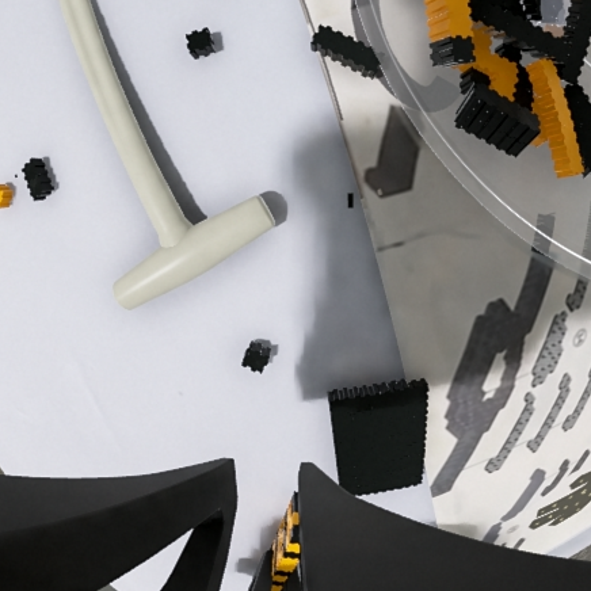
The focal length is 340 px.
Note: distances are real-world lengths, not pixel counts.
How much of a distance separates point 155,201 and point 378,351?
79 mm

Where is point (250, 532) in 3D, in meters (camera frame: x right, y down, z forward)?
(-0.022, 0.113, 0.137)

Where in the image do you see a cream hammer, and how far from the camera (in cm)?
(185, 244), 8.4 cm

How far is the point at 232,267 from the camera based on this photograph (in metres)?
0.098

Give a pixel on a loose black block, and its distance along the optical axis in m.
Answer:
(44,186), 0.086 m

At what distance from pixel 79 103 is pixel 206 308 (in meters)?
0.079

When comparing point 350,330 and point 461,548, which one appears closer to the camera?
point 461,548

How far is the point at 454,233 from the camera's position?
0.299ft

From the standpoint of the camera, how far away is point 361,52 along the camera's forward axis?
7.1 cm

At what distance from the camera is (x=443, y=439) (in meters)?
0.115

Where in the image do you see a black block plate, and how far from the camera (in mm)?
(397, 414), 106 mm

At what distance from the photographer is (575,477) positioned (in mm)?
130

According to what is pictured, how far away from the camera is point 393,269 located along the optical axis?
95 mm

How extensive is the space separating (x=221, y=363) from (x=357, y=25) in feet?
0.361

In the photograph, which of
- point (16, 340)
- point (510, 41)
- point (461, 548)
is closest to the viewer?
point (461, 548)

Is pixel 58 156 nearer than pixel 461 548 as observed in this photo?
No

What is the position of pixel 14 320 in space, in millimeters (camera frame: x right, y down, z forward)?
(-114, 15, 108)

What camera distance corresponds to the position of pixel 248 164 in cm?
8.9

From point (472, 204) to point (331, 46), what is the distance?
6.0cm

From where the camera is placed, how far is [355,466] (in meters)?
0.114
